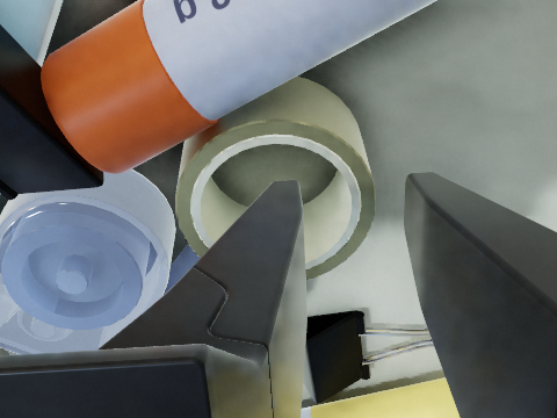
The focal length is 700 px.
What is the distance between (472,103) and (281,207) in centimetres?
5.0

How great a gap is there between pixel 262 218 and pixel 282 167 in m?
0.043

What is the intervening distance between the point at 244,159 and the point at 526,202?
0.186 feet

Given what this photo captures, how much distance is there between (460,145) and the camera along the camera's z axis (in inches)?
5.11

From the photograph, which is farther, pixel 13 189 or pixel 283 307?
pixel 13 189

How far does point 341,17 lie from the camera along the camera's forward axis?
9.4cm

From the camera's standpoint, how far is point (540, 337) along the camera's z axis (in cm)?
6.6

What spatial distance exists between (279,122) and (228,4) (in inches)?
0.78

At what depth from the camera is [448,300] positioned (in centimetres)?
9.0

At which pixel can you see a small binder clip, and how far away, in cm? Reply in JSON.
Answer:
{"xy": [339, 334], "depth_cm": 15.0}

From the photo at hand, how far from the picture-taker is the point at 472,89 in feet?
0.405

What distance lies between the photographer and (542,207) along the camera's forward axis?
5.46 inches

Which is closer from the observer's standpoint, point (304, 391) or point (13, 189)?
point (13, 189)

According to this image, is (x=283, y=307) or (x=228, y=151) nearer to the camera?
(x=283, y=307)

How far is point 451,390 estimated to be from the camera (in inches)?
3.65

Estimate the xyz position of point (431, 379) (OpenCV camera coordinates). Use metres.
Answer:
(0.037, 0.041, 0.166)

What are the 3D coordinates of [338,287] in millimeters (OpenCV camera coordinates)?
(13, 17, 149)

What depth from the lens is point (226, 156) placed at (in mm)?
109
